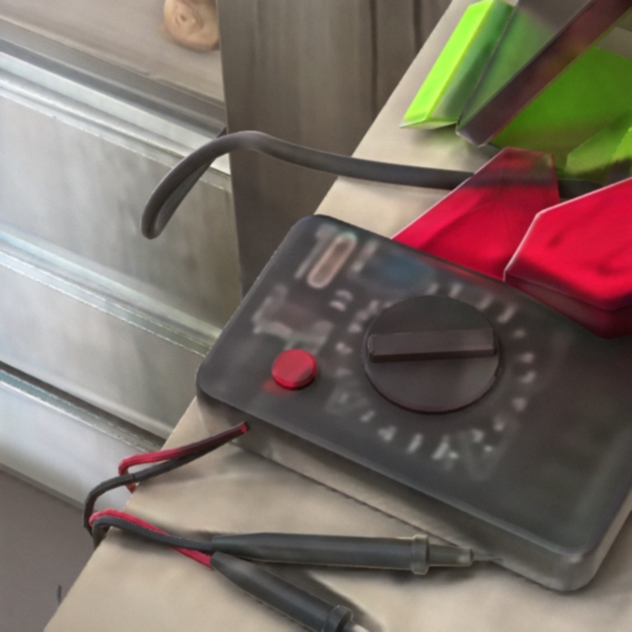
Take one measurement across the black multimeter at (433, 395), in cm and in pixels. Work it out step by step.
True size ≈ 7.8 cm
Endpoints: (381, 510), (489, 275)
Apparent size = √((489 - 381)² + (510 - 275)²) = 259 px
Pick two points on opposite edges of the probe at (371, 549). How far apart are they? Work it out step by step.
True size ≈ 8.0 cm
Endpoints: (212, 536), (502, 561)
Apparent size = √((502 - 212)² + (561 - 536)²) = 291 px
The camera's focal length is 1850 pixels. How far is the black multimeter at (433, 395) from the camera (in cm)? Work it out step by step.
Depth = focal length × true size / apparent size = 1850 × 7.8 / 259 = 55.7 cm
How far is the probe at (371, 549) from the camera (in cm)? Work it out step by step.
Depth = focal length × true size / apparent size = 1850 × 8.0 / 291 = 50.9 cm
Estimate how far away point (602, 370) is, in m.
0.52
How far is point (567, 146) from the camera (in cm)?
59.7
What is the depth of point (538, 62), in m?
0.54
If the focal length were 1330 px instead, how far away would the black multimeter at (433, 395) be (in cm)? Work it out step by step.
Depth = focal length × true size / apparent size = 1330 × 7.8 / 259 = 40.1 cm
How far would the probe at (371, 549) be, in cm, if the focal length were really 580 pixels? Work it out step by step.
Depth = focal length × true size / apparent size = 580 × 8.0 / 291 = 15.9 cm
